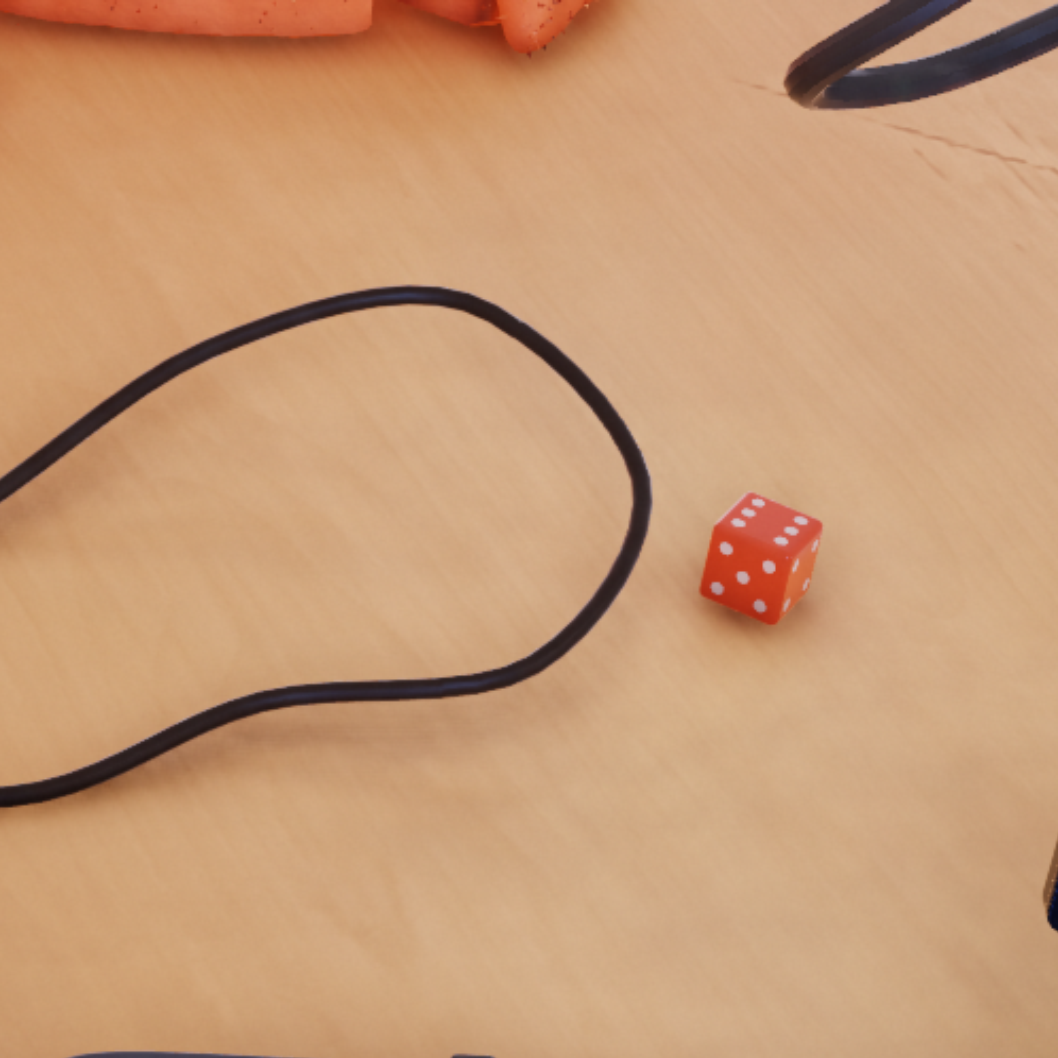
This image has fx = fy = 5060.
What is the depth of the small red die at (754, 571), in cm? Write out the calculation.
Physical size: about 2.0 cm
Opposite edges: (738, 611), (782, 505)
Apparent size = sqrt((782 - 738)^2 + (611 - 505)^2) = 115 px
Depth = focal length * physical size / apparent size = 5060 * 2.0 / 115 = 88.0 cm
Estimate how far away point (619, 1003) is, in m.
0.780
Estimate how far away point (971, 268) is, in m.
0.990
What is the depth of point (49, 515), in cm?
85.1
